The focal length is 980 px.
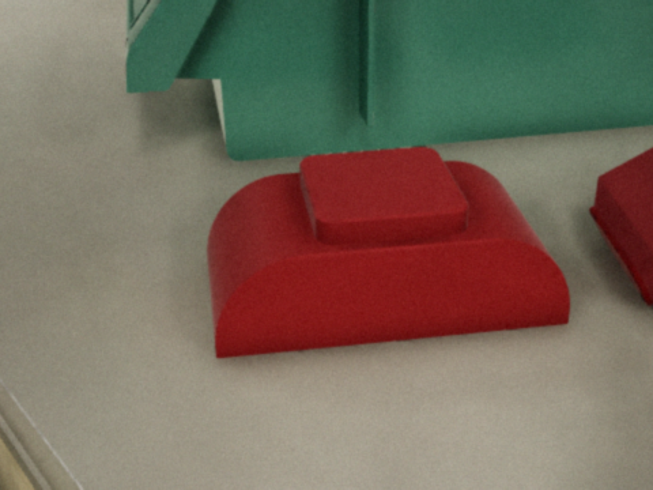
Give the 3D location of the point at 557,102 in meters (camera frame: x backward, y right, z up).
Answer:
(-0.246, 0.058, 0.036)

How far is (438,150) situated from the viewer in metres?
0.243

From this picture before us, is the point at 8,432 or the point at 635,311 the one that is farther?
the point at 635,311

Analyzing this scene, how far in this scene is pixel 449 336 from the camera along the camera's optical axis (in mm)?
175

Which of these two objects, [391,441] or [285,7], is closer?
[391,441]

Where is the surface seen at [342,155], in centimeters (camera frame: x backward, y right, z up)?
(-18.4, 0.3, 1.7)

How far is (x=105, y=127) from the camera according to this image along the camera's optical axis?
0.848 feet

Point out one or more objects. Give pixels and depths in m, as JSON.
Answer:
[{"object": "arched red block", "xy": [437, 256], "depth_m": 0.166}]

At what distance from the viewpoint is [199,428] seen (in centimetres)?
15.5

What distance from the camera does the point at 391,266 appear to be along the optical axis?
16.5cm

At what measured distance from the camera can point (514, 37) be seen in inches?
9.27

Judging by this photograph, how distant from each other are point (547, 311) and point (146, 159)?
0.111m

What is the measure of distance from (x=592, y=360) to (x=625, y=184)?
40 millimetres

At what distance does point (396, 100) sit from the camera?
23.8cm

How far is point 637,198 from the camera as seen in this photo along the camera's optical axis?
7.30 inches

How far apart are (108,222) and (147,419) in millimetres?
68

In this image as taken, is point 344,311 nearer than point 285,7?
Yes

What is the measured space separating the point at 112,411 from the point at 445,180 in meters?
0.070
